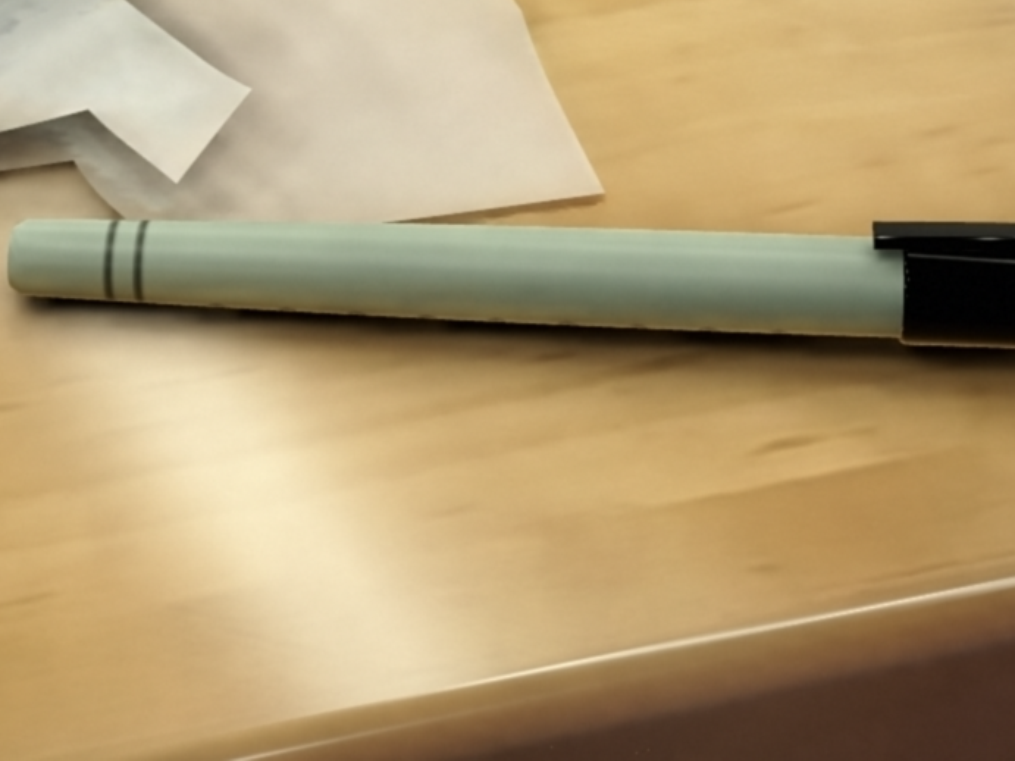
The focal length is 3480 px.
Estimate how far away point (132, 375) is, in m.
0.346
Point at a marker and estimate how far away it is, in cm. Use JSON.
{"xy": [767, 269], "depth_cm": 34.5}
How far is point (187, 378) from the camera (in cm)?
34.6
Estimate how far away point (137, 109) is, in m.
0.366
